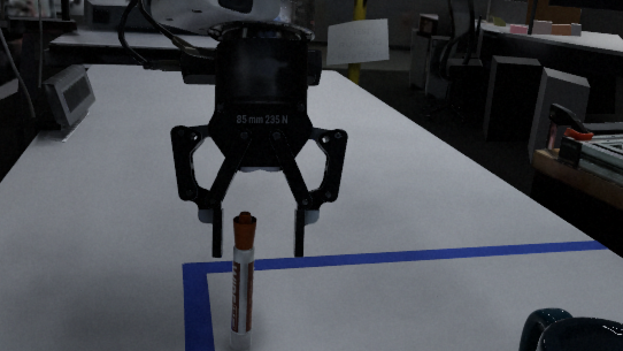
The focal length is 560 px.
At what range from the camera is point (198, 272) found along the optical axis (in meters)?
0.588

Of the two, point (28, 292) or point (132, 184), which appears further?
point (132, 184)

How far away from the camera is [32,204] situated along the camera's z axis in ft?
2.354

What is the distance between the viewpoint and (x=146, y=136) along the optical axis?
1.020 metres

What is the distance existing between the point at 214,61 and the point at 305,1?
0.385ft

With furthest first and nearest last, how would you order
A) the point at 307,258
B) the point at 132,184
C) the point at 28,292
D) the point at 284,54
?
1. the point at 132,184
2. the point at 307,258
3. the point at 28,292
4. the point at 284,54

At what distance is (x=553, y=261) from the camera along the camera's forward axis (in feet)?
2.163

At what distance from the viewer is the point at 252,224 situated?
436mm

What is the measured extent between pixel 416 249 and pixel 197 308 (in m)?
0.274

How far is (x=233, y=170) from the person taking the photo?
43.7 cm

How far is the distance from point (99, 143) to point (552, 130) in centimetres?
76.3

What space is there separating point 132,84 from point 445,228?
99.8 centimetres

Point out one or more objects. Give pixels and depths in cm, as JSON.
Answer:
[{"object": "brown marker", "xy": [241, 261], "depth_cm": 44.5}]

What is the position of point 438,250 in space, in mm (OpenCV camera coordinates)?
(152, 88, 668)

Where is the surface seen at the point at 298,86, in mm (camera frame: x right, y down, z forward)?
(-11, -70, 434)

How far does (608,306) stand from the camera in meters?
0.574

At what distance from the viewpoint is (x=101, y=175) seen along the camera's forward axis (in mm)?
825
